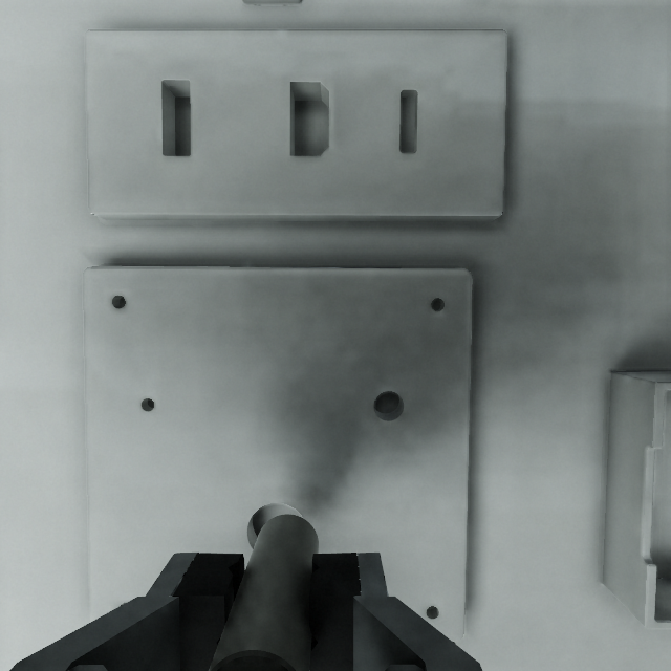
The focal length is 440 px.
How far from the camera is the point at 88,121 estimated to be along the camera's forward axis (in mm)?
122

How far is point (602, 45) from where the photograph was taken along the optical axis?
12.7 centimetres

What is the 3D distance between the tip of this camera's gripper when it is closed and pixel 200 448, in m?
0.045

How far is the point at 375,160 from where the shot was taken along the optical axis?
0.401 ft

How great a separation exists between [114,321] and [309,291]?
5.6 centimetres

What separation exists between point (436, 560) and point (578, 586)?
48 mm

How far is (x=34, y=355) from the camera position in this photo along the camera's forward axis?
13.4 centimetres

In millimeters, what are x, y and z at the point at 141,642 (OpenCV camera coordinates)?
(-32, 51, 72)

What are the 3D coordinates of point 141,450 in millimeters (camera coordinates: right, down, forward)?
(-56, 33, 127)

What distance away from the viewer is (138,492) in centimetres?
12.8

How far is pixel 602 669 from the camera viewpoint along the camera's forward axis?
137 mm

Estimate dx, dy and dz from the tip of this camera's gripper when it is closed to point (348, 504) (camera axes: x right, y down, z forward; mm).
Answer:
(16, -6, 28)

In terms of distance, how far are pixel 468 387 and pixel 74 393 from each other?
11.8 cm

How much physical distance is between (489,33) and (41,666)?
0.540 feet

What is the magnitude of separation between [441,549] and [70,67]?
178mm

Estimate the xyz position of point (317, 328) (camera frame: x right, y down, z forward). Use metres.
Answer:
(-0.005, -0.002, 0.125)

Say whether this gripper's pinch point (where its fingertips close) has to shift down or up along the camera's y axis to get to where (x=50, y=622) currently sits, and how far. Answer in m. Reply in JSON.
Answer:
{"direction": "down", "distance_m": 0.035}

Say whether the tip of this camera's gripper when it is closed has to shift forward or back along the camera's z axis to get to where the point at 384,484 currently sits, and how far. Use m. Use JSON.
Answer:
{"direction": "forward", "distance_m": 0.028}

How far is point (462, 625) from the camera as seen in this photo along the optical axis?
12.9cm

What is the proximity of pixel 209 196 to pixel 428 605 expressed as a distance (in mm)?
134

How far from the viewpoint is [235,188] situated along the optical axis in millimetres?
123

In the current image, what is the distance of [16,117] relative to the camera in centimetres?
13.0
